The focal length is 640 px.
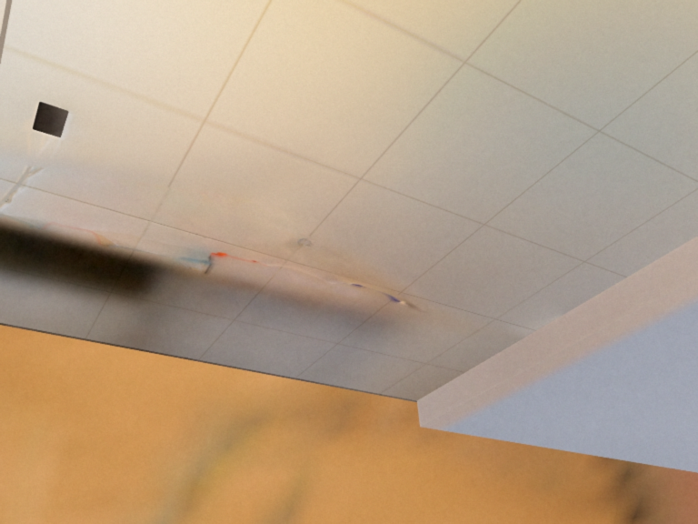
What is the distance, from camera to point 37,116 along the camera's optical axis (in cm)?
173.5

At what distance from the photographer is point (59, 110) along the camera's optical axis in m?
1.721

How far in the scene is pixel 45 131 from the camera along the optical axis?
1781 mm

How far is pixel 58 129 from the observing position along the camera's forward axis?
1.779 metres

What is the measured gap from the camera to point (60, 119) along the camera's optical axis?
174.9cm

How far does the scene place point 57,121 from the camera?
69.03 inches

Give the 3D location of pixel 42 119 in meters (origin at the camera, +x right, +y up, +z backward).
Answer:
(-0.833, 0.386, -1.744)

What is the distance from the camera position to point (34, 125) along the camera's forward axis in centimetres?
176.1

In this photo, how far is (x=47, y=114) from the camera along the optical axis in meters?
1.729

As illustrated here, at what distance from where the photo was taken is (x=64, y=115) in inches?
68.45
